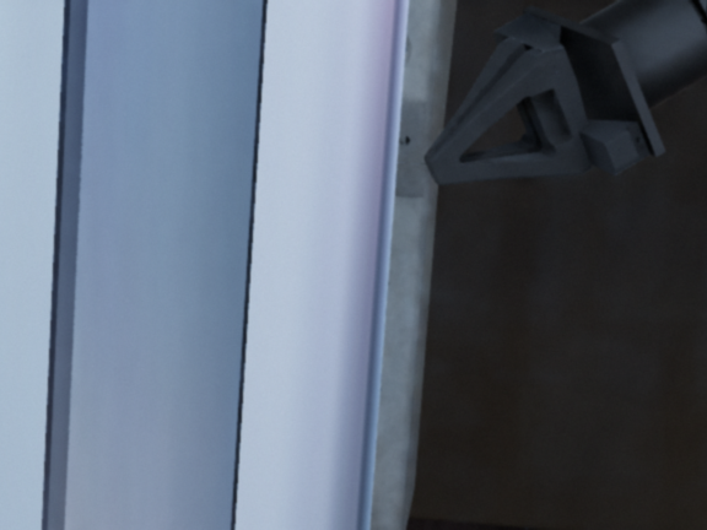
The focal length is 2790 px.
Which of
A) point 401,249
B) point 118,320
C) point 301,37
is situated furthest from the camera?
point 401,249

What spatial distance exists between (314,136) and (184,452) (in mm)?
120

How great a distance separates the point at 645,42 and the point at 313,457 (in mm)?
599

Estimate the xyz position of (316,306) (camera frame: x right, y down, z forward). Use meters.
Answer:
(-0.011, 0.012, 0.844)

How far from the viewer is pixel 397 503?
77.75 inches

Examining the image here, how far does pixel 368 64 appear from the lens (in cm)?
83.1

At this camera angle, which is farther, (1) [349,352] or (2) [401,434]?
(2) [401,434]

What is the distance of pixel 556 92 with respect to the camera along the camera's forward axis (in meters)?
1.40

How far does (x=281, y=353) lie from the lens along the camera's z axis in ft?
2.77

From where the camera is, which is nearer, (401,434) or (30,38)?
(30,38)

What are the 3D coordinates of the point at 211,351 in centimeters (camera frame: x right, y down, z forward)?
(-4.4, 2.7, 87.7)

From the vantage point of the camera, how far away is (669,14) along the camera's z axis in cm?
141.4

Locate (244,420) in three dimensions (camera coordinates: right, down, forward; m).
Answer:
(-0.033, 0.047, 0.844)

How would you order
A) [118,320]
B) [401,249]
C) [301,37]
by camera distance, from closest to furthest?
1. [301,37]
2. [118,320]
3. [401,249]

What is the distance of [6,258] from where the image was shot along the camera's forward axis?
845 mm

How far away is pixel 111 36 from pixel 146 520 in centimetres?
15.6

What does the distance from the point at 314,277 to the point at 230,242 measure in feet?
0.13

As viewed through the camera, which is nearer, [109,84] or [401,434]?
[109,84]

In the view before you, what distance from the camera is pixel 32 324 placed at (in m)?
0.84

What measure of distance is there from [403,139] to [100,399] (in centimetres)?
114.9

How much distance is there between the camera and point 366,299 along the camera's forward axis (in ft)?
2.79

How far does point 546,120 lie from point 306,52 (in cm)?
60.2

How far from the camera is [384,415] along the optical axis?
196.0 centimetres
